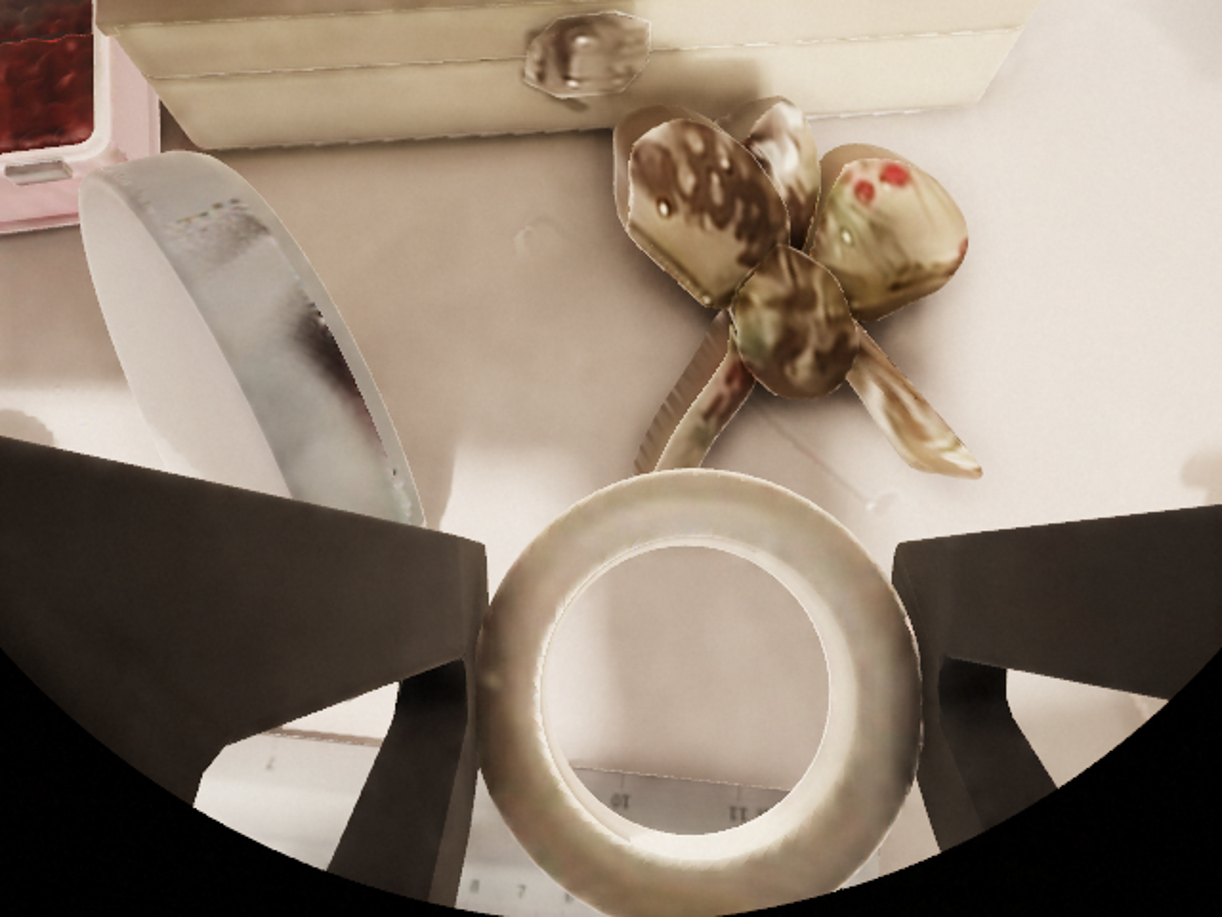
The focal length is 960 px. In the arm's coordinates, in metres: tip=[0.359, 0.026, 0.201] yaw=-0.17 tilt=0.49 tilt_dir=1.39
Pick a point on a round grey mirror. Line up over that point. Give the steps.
Round grey mirror: pixel (268, 407)
Where the gripper would land: (641, 657)
Gap right in the image ≈ -0.054 m
Gap up in the image ≈ 0.029 m
Image right, in the arm's axes = (cos(yaw), sin(yaw)) = (cos(-0.17), sin(-0.17)) = (0.986, -0.169)
Image up, in the arm's axes = (-sin(yaw), cos(yaw)) = (0.169, 0.986)
Move = gap right × image right + gap up × image up = -0.054 × (0.986, -0.169) + 0.029 × (0.169, 0.986) = (-0.048, 0.038) m
Target = tip + move = (0.359, 0.026) + (-0.048, 0.038) = (0.311, 0.064) m
Distance to move = √((-0.048)² + 0.038²) = 0.061 m
Lined up before the move (within 0.02 m)? 0.061 ≥ 0.02, so no
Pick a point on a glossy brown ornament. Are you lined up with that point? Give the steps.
Glossy brown ornament: pixel (703, 220)
Where the gripper would land: (641, 657)
Gap right in the image ≈ 0.014 m
Gap up in the image ≈ 0.100 m
Image right, in the arm's axes = (cos(yaw), sin(yaw)) = (cos(-0.17), sin(-0.17)) = (0.986, -0.169)
Image up, in the arm's axes = (-sin(yaw), cos(yaw)) = (0.169, 0.986)
Move = gap right × image right + gap up × image up = 0.014 × (0.986, -0.169) + 0.100 × (0.169, 0.986) = (0.031, 0.096) m
Target = tip + move = (0.359, 0.026) + (0.031, 0.096) = (0.390, 0.122) m
Distance to move = √(0.031² + 0.096²) = 0.101 m
Lined up (within 0.02 m)? 0.101 ≥ 0.02, so no
